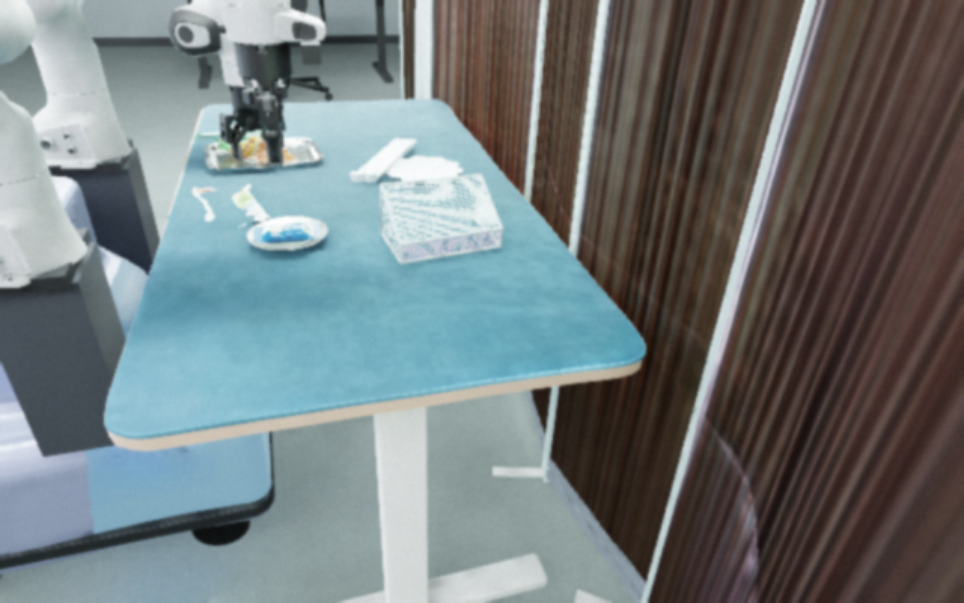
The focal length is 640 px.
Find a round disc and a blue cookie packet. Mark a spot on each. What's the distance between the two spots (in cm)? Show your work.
Round disc: pixel (306, 219), depth ≈ 116.1 cm
Blue cookie packet: pixel (283, 232), depth ≈ 108.9 cm
Gap in the image plane ≈ 3.8 cm
Depth gap = 116.1 − 108.9 = 7.2 cm
Distance = √(gap in the image plane² + depth gap²) = √(3.8² + 7.2²) = 8.1 cm
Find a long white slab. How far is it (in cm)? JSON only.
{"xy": [374, 171], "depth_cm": 137.6}
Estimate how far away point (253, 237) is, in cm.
108.8
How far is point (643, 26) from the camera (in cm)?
99.0
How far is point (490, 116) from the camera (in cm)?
177.8
